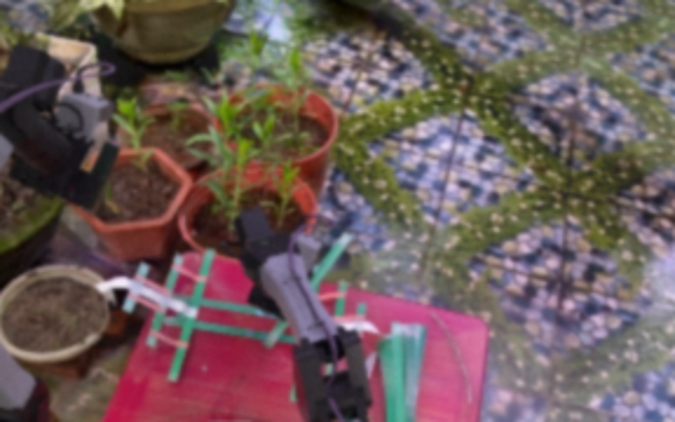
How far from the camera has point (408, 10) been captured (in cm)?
298.1

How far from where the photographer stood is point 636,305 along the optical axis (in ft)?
6.77

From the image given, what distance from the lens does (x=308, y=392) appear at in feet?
2.95

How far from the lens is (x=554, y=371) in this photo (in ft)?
6.20

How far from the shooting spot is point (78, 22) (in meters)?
2.76

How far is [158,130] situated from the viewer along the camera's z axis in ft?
7.34

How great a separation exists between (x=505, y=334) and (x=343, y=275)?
1.627 feet

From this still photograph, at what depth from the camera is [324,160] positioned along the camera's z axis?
2091 millimetres

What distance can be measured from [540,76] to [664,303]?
1070 millimetres

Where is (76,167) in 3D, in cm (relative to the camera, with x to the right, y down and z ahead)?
(-36.0, -5.5, 101.7)

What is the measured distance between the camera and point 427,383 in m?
1.27

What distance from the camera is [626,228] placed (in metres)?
2.28

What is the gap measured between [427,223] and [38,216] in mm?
1107

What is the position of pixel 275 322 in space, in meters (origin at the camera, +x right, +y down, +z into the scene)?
(-0.117, 0.215, 1.340)

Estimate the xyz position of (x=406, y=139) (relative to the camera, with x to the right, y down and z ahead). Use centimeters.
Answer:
(24.2, -23.6, 247.6)
